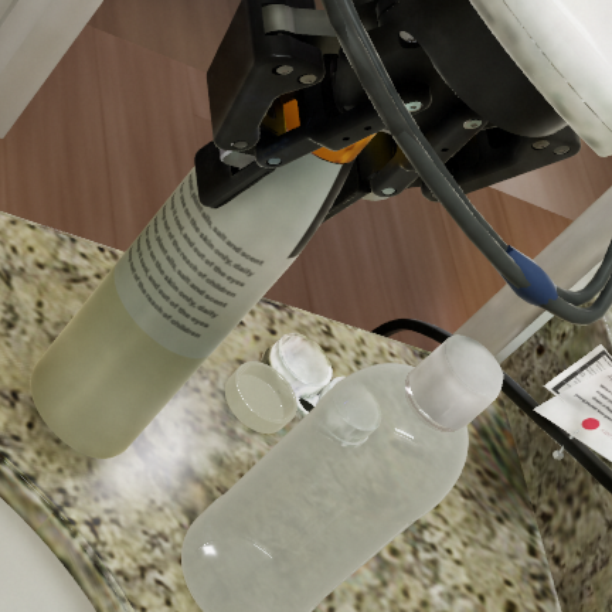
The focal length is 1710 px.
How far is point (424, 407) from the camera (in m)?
0.618
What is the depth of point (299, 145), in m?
0.556
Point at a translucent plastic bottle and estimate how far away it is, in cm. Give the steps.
Location: (340, 489)
Edge pixels: (272, 447), (370, 559)
Size in the image = √((370 - 272)² + (559 - 447)²) = 149 px
Physical size ≈ 5.7 cm
Depth = focal length × physical size / size in the image = 1710 × 5.7 / 149 = 65.4 cm
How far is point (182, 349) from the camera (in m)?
0.632
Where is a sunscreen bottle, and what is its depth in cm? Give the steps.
Location: (99, 414)
Edge pixels: (134, 240), (237, 323)
Size in the image = √((237 - 134)² + (323 - 240)²) = 132 px
Physical size ≈ 4.9 cm
Depth = focal length × physical size / size in the image = 1710 × 4.9 / 132 = 63.5 cm
